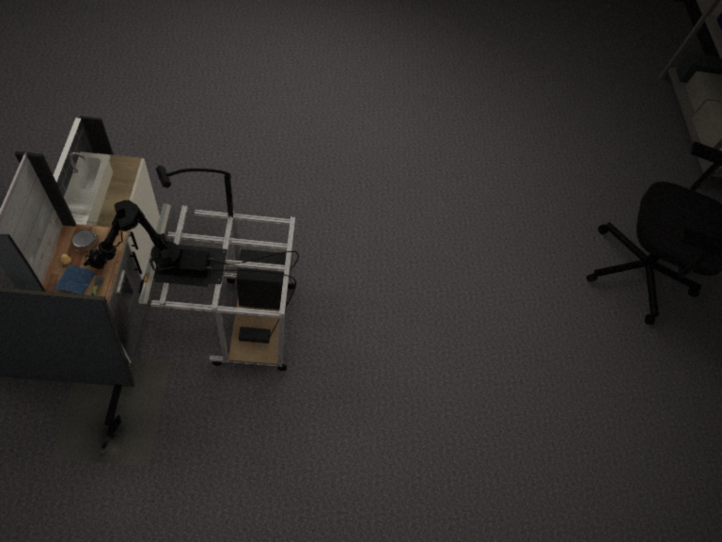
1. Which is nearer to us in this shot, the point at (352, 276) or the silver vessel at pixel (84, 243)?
The silver vessel at pixel (84, 243)
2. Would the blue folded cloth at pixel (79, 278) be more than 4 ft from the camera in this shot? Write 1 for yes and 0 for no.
1
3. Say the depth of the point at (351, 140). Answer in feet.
11.8 ft
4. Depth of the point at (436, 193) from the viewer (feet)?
11.3 ft
